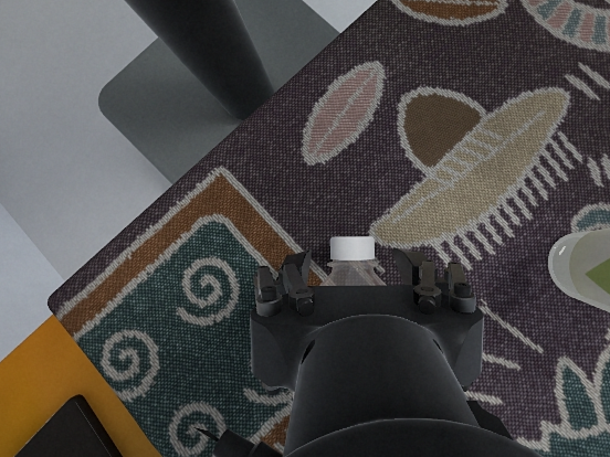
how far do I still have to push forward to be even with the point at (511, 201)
0.034 m along the approach axis.
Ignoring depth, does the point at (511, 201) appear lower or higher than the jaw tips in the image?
In the image, the point at (511, 201) appears higher than the jaw tips.
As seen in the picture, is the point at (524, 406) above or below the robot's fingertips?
The point at (524, 406) appears below the robot's fingertips in the picture.
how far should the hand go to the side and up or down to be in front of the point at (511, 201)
0.143 m to the right and 0.036 m up should do it.
